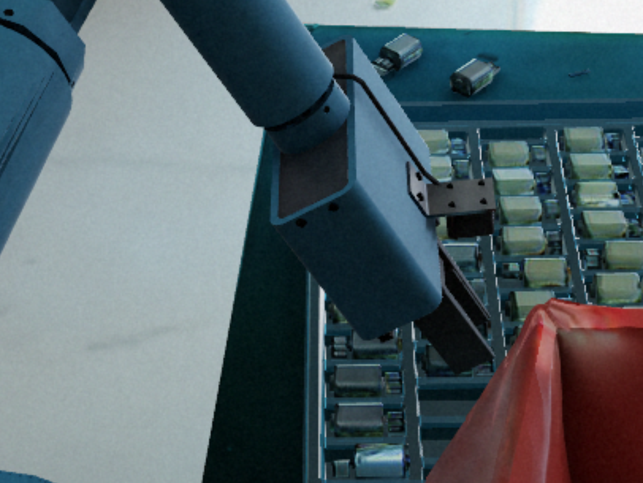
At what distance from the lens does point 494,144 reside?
1.082 metres

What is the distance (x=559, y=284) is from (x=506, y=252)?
0.137 feet

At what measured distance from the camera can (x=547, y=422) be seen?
1.961 feet

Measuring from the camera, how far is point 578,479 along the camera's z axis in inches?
26.29

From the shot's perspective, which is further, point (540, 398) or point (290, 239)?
point (290, 239)

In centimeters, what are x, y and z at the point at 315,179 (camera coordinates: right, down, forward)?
(-0.3, -2.9, 79.3)

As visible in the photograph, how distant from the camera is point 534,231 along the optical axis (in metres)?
1.007

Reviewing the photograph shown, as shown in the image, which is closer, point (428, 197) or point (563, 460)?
point (563, 460)

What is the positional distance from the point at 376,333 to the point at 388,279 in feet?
0.111

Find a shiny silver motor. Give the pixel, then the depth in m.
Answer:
[372,463], 0.854 m

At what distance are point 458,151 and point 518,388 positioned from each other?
495mm

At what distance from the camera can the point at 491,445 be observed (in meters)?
0.617

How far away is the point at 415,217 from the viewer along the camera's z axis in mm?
835

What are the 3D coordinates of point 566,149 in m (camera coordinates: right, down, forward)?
(0.157, -0.059, 1.087)

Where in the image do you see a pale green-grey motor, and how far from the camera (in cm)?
[618, 289], 96.3 cm

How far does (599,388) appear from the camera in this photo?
2.108 feet

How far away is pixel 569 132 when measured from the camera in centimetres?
109.2

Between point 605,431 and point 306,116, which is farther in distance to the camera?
point 306,116
